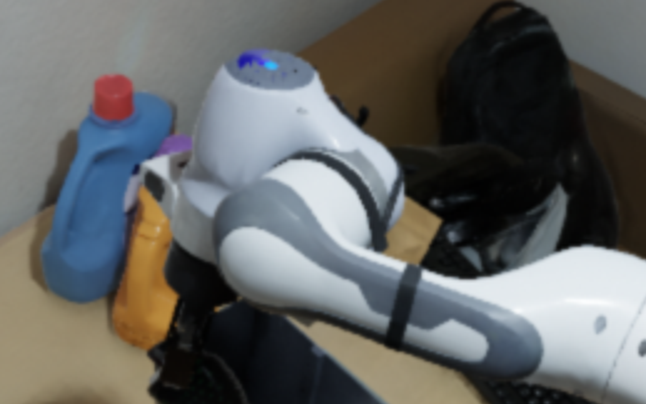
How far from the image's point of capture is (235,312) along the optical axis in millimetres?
1536

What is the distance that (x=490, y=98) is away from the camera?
7.798 feet

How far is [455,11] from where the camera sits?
2.53 m

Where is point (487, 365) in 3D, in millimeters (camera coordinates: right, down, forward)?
(116, 116, 1022)

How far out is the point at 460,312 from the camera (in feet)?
3.32

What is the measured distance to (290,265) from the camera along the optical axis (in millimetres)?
1038

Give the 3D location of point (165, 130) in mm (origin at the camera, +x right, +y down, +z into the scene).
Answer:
(-213, -96, 1955)

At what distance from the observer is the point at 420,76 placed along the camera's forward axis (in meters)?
2.45

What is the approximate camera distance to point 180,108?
234.3cm

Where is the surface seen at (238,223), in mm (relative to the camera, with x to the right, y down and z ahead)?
(-62, 15, 1047)

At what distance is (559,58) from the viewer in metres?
2.48

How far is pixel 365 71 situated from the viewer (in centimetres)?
236.3
